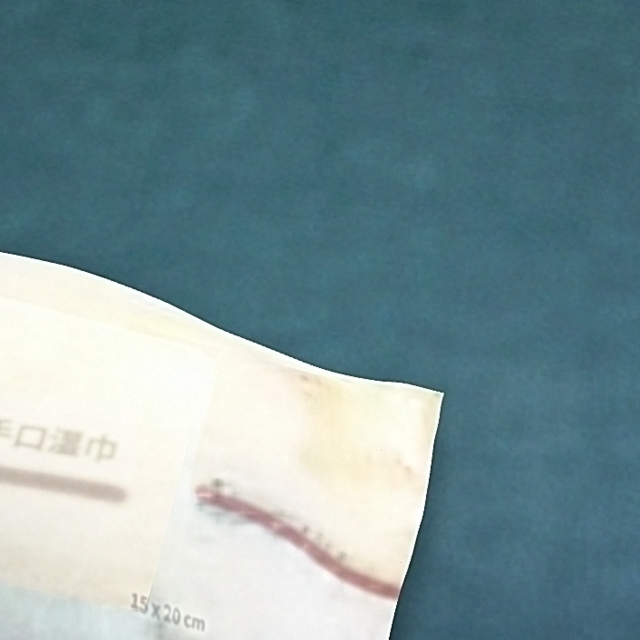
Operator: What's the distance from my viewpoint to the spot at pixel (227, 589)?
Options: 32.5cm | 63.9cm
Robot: 32.5cm
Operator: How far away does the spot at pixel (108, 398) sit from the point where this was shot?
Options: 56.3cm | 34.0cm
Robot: 34.0cm
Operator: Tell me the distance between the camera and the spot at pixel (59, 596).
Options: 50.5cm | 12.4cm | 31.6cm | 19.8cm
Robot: 31.6cm
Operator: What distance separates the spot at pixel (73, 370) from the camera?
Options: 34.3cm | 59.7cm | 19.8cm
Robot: 34.3cm
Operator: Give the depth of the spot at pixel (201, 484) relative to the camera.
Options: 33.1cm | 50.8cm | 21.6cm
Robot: 33.1cm
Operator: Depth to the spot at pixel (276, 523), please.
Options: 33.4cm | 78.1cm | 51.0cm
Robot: 33.4cm
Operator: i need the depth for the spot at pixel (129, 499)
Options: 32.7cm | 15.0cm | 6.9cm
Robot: 32.7cm
